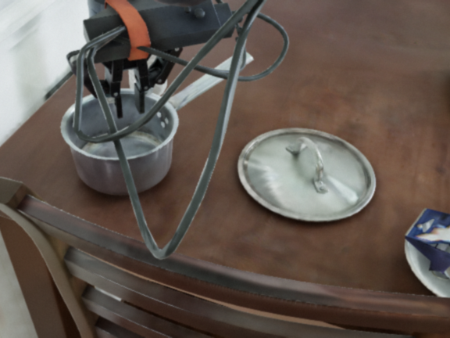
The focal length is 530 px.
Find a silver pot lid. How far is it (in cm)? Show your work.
Position in the image: (318, 160)
Edges: (238, 161), (374, 188)
Apparent span = sqrt((374 - 238)**2 + (188 - 161)**2) = 139 px
Actual span ~ 19.0 cm
Distance from the camera = focal length * actual span / apparent span = 530 * 19.0 / 139 = 72.4 cm
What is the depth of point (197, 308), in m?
0.526
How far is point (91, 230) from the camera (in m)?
0.434
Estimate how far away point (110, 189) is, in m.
0.690
